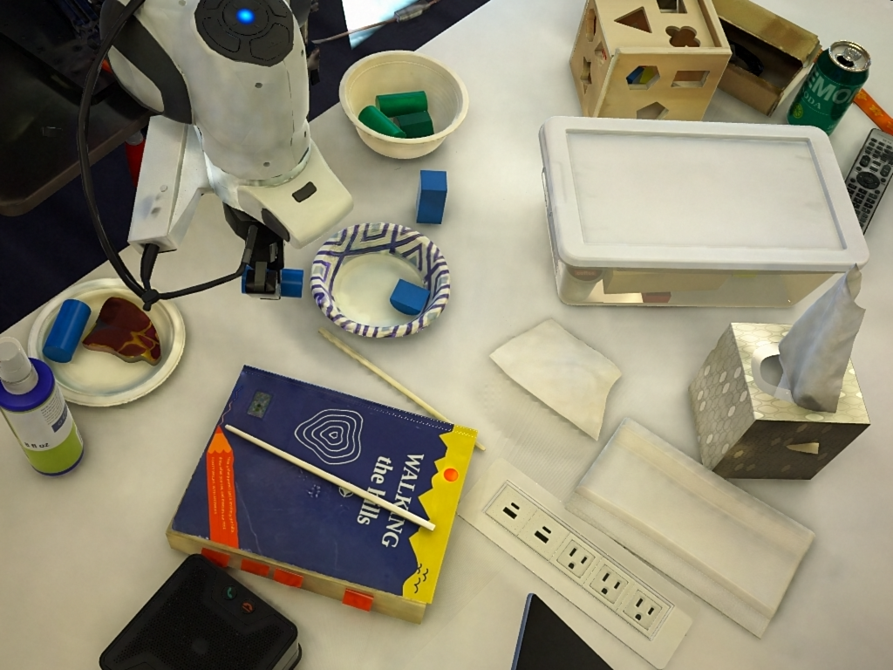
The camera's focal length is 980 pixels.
Input: hey which is further back, the clear plastic bin at (787, 282) or the white strip at (620, 603)
Output: The clear plastic bin.
Input: how long is the white rectangular slab actually, not in the image
(in meters)
Output: 0.218 meters.
Input: what depth is the white rectangular slab at
(in meters)
Output: 0.969 meters.
Input: Width of the white rectangular slab please. (in meters)
Output: 0.116 meters.
Input: Which is closest to the camera between the patterned bowl at (360, 265) and the blue book at (242, 525)?
Output: The blue book.
Input: what is distance between the patterned bowl at (360, 265) and the clear plastic bin at (787, 282)
(in meters)
Output: 0.470 meters.
Input: What's your best estimate of how long the lidded plastic container at (669, 220) is in meters?
Output: 0.334 meters.
